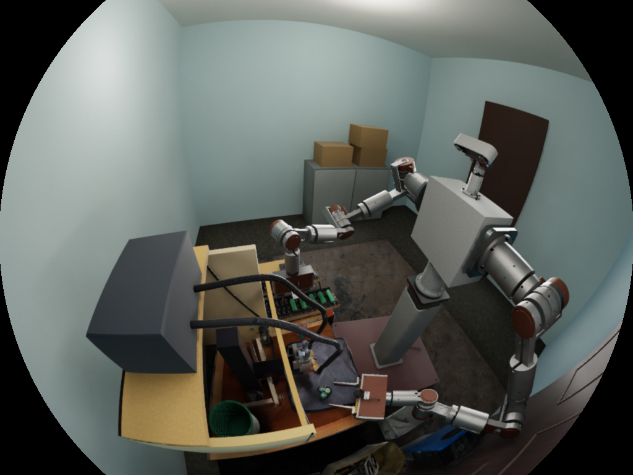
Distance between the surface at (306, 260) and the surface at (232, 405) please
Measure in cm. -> around 188.1 cm
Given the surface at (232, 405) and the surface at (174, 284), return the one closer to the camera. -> the surface at (174, 284)
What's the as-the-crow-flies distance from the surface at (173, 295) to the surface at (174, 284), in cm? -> around 1.8 cm
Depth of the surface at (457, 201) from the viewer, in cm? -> around 54.6 cm
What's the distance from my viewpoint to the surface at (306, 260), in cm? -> around 231.8 cm
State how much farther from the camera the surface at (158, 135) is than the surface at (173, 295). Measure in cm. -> around 107.2 cm
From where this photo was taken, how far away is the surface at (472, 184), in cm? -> around 53.7 cm
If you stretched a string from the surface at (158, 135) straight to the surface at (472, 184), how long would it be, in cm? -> around 205.7 cm
